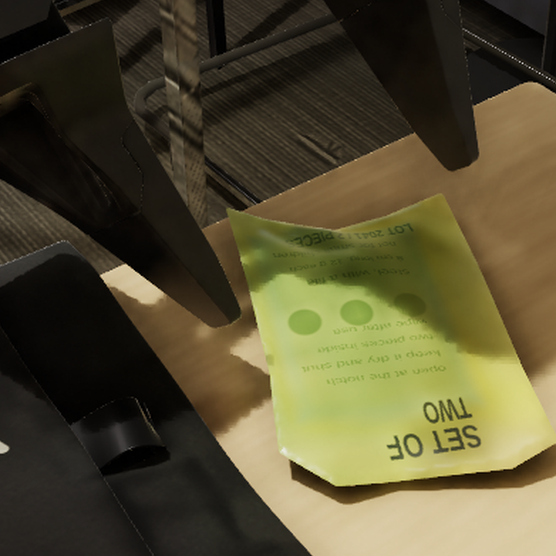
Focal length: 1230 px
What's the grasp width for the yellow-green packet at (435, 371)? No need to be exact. About 0.06 m across.
